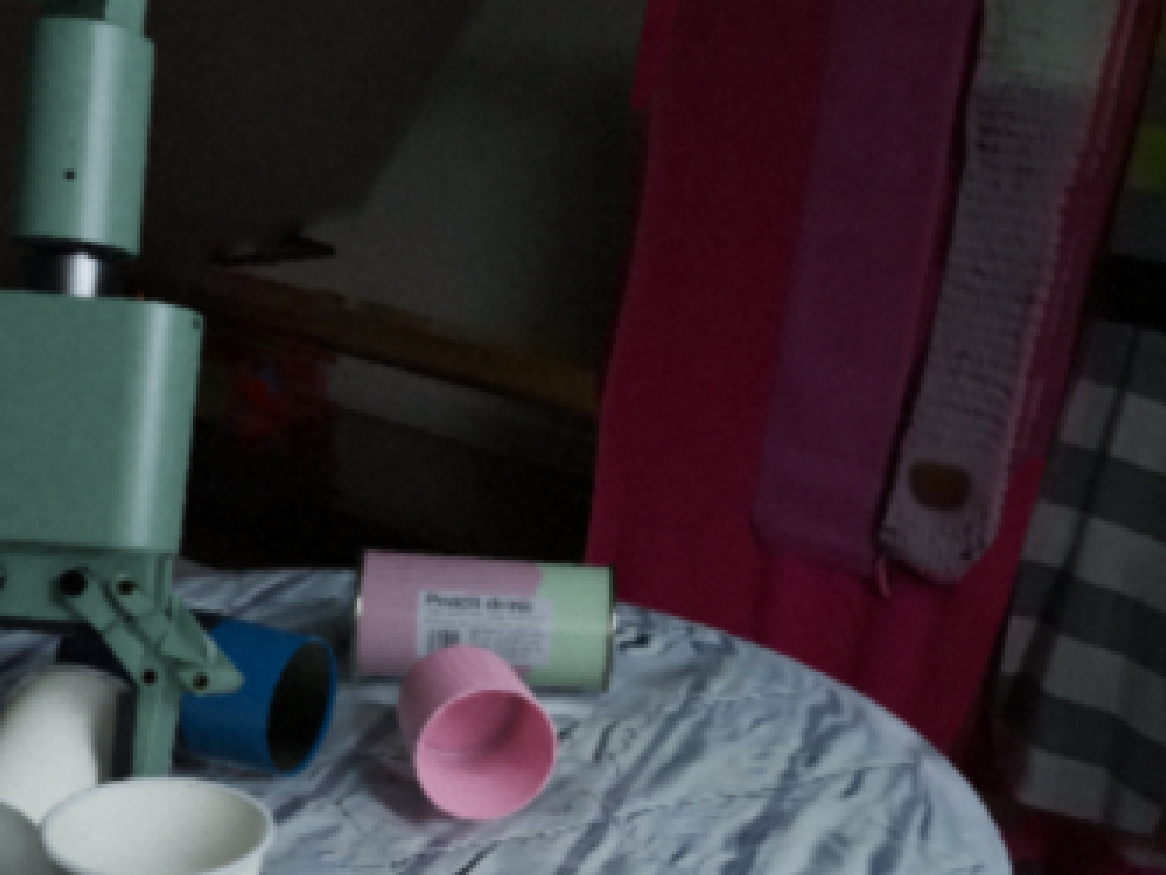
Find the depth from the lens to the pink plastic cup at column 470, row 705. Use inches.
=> 32.4 in
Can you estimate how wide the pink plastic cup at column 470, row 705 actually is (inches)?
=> 2.5 in
